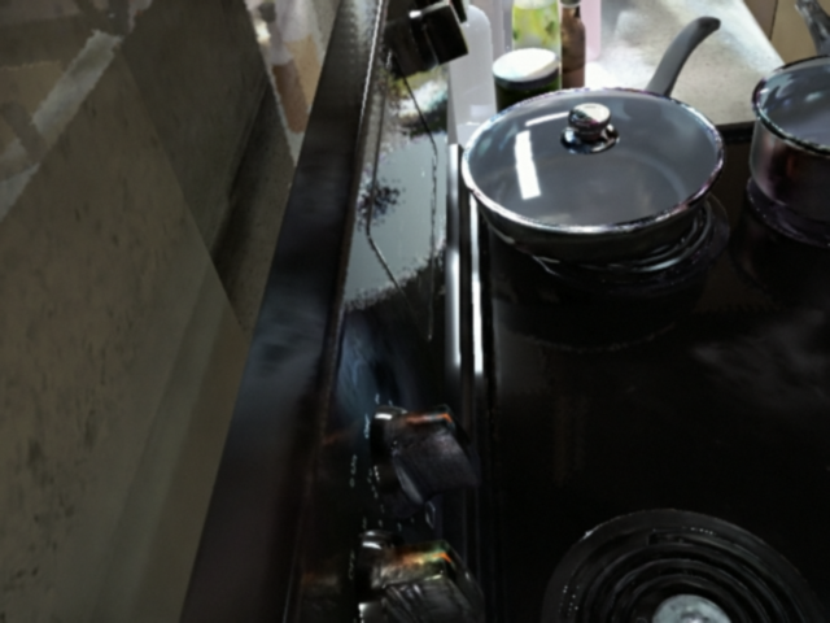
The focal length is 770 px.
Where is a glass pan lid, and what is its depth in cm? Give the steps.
Position in the image: (560, 148)
Edges: (461, 160), (725, 160)
Span in the image = 725 - 461 = 264 px
True span ≈ 26.3 cm
Depth = focal length · true span / span in the image = 770 · 26.3 / 264 = 76.7 cm
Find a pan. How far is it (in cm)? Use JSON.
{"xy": [629, 247], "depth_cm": 73.7}
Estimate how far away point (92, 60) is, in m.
0.38
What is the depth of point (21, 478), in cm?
30.3
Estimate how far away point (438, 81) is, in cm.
76.0
